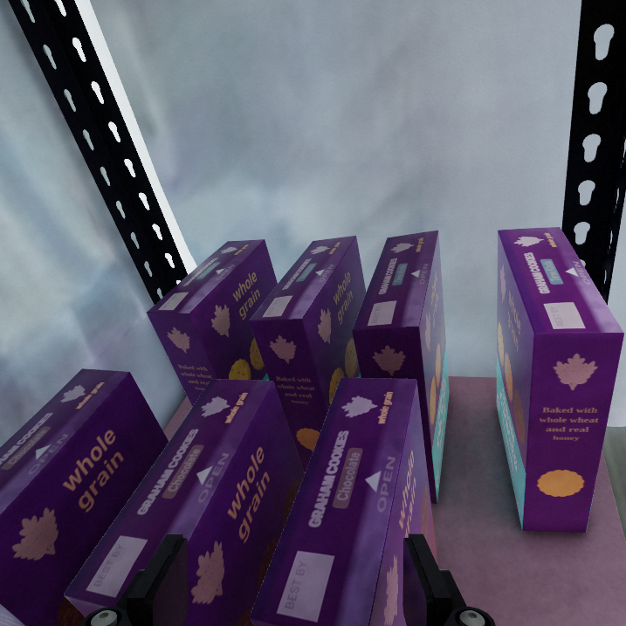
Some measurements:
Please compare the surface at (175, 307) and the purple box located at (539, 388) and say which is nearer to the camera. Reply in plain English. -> Comparing the surface at (175, 307) and the purple box located at (539, 388), the smaller distance from the camera belongs to the purple box located at (539, 388).
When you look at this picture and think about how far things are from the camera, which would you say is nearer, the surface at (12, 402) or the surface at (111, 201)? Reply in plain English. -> Out of the surface at (12, 402) and the surface at (111, 201), closest to the camera is the surface at (12, 402).
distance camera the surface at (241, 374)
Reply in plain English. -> From the look of it, the surface at (241, 374) is 17.4 in from the camera.
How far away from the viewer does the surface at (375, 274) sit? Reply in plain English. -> From the lens, the surface at (375, 274) is about 14.6 in away.
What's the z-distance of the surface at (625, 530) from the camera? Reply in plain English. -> The camera is separated from the surface at (625, 530) by 17.0 in.
